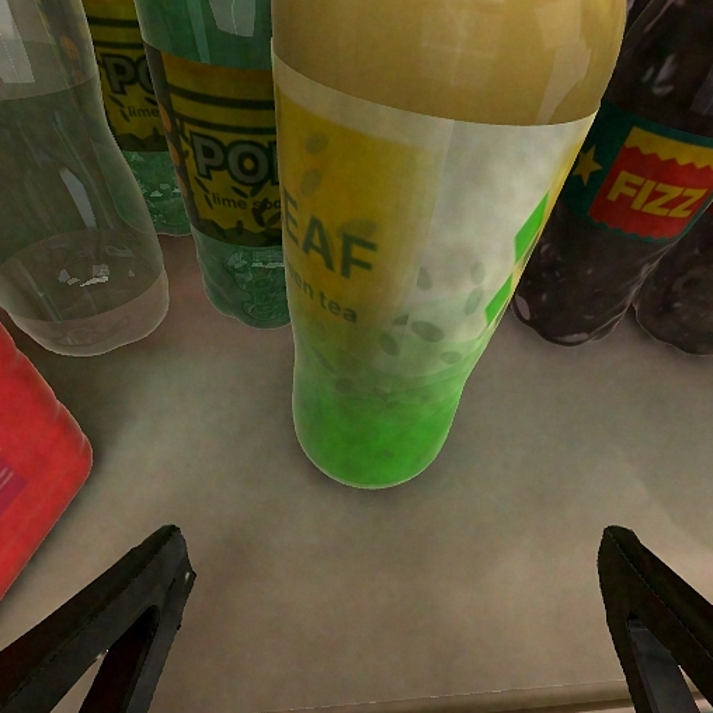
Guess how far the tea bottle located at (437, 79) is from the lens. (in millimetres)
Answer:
54 mm
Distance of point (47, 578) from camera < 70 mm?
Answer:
No
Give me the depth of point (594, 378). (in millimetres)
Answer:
217 mm
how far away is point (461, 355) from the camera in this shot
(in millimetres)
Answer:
106 mm
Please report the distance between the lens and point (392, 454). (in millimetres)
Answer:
141 mm
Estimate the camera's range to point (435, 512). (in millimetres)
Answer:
167 mm
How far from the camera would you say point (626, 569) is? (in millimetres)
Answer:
77 mm
